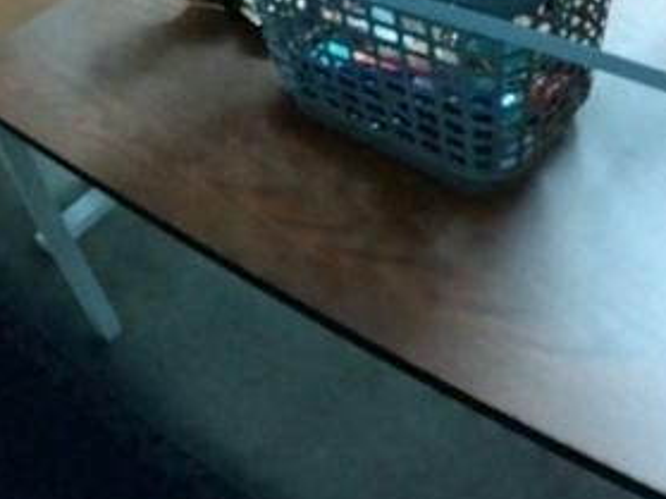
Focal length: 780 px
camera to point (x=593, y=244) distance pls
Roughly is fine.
Maybe 0.8 metres.
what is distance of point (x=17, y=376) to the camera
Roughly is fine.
It's about 1.7 metres away.
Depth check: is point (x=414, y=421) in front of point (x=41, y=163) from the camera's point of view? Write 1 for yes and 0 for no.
1
